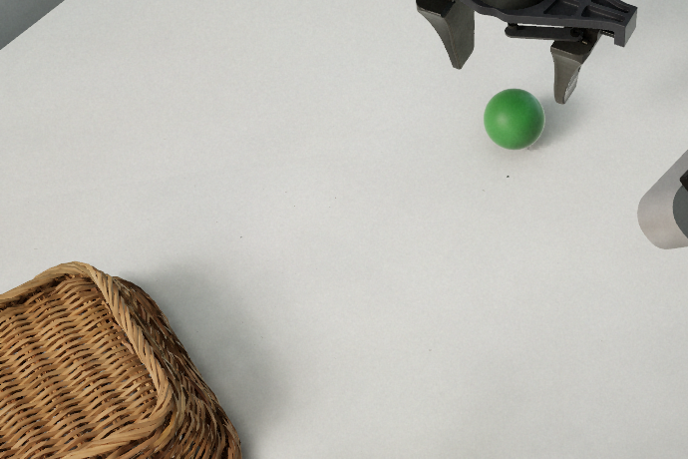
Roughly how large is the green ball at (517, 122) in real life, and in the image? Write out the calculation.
True size ≈ 4.4 cm
Endpoints: (492, 97), (536, 141)
Size in pixels = √((536 - 492)² + (141 - 97)²) = 62 px
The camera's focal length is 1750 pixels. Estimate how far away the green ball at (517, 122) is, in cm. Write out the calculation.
Depth = focal length · true size / size in pixels = 1750 · 4.4 / 62 = 124.2 cm
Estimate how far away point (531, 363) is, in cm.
113.0
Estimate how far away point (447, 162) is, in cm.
125.3
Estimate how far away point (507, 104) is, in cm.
122.5
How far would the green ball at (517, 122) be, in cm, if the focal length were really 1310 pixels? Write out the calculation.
Depth = focal length · true size / size in pixels = 1310 · 4.4 / 62 = 93.0 cm
